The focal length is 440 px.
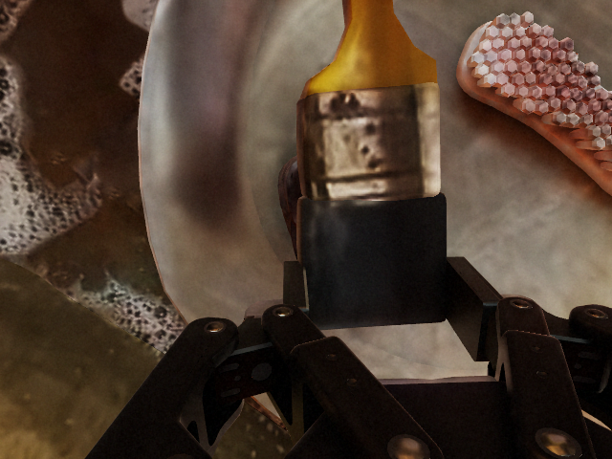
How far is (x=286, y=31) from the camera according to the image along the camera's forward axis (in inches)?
10.64

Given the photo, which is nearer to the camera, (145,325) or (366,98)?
(366,98)

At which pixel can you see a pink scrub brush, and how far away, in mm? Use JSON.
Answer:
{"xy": [533, 85], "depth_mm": 264}

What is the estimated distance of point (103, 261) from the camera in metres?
0.31

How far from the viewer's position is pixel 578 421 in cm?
7.9

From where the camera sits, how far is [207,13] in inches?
8.68

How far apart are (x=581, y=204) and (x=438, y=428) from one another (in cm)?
27.4

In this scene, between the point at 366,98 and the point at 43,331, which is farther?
the point at 43,331

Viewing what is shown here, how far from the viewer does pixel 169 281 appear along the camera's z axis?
214mm

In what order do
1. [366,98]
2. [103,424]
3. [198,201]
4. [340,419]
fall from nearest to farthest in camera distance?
[340,419]
[366,98]
[198,201]
[103,424]

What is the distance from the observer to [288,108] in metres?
0.28

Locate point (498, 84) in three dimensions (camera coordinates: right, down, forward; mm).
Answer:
(112, -84, 254)

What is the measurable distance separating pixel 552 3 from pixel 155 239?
0.28 m

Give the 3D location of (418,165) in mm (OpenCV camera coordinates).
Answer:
(40, -23, 158)

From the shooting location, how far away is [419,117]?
0.512 feet

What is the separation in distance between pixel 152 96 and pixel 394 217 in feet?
0.40

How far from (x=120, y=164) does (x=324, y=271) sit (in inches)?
7.75

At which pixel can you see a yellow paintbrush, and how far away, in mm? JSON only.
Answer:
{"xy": [365, 200], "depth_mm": 158}

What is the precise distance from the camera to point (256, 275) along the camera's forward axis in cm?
27.1
